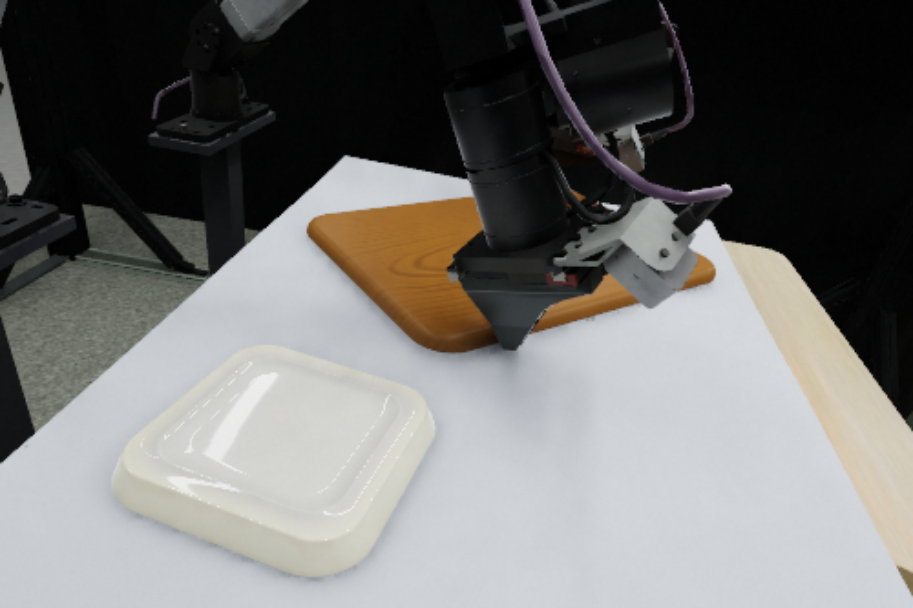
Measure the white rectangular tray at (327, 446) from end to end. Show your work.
Physical size ~ 14.5 cm
Edges: (167, 408), (398, 500)
Size in pixels = sqrt((398 - 167)**2 + (500 - 408)**2) = 249 px
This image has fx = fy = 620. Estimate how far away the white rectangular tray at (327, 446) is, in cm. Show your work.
Distance = focal length * physical size / size in pixels = 620 * 14.5 / 249 = 36.1 cm
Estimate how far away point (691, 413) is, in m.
0.46
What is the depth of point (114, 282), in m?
1.76
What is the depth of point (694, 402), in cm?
46.9
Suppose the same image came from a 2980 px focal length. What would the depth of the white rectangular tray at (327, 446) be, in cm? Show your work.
Distance = focal length * physical size / size in pixels = 2980 * 14.5 / 249 = 173.5 cm
